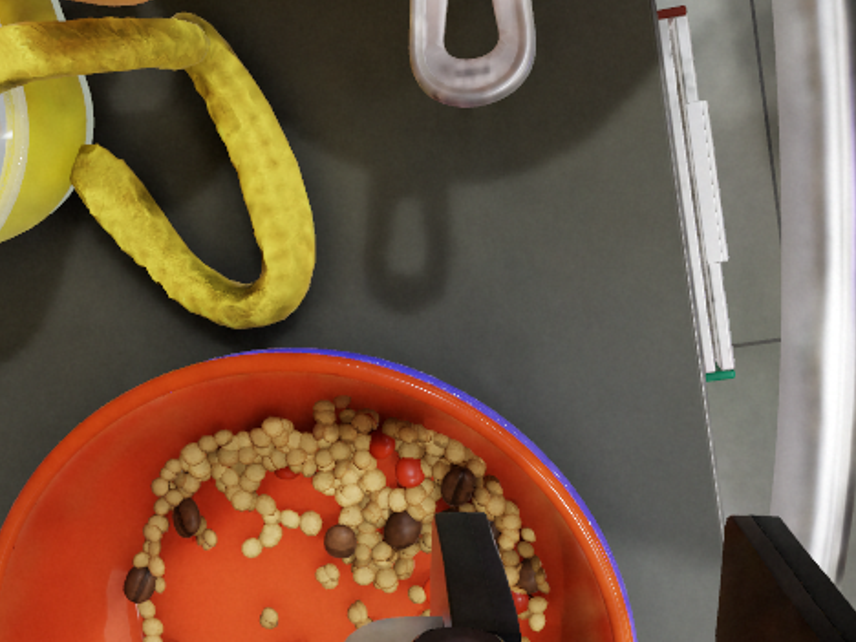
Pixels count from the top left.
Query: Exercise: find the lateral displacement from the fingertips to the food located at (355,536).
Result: Left 3.5 cm
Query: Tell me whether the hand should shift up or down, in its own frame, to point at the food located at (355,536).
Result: Down
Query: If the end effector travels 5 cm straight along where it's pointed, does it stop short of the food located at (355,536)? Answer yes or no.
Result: Yes
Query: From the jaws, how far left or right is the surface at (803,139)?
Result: Right 9.2 cm
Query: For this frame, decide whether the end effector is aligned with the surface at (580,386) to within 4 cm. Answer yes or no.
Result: Yes
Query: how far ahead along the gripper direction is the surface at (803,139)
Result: Around 19.3 cm
